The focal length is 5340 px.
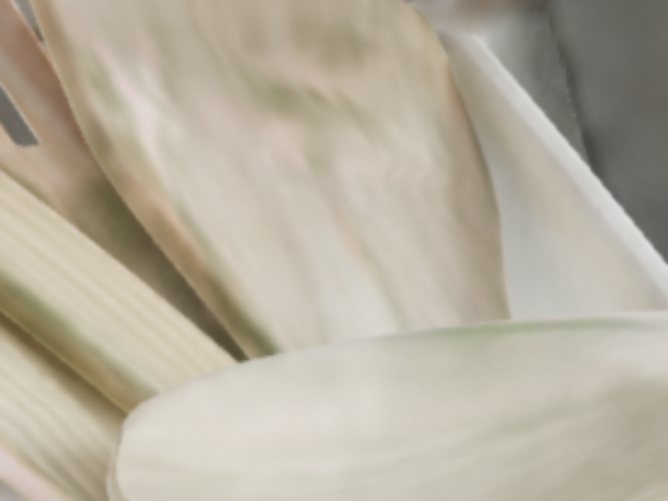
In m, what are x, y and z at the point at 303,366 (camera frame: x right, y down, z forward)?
(-0.003, 0.013, 0.606)

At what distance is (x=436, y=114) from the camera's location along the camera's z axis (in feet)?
2.313

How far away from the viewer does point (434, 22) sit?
0.726 meters

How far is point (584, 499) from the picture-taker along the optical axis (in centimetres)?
58.4

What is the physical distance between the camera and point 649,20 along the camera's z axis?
722 mm

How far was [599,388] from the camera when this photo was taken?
0.606 meters

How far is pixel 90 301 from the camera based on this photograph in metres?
0.636

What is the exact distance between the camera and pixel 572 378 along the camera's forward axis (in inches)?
23.93

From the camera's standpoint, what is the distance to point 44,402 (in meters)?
0.615

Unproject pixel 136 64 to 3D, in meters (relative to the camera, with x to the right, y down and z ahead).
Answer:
(-0.025, -0.024, 0.690)
